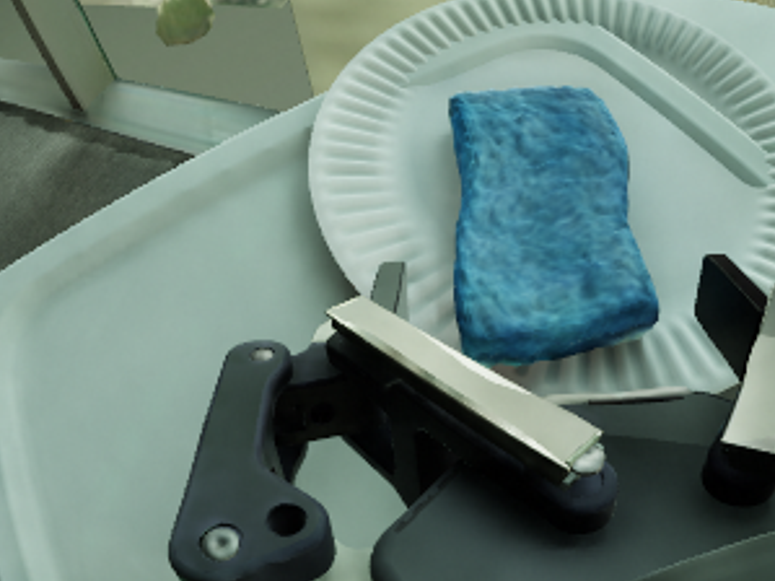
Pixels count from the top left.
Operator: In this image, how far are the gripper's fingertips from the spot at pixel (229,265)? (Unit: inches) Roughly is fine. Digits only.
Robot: 5
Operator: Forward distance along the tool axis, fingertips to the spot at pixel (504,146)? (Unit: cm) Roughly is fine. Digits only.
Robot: 5
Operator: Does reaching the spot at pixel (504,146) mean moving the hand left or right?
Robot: left
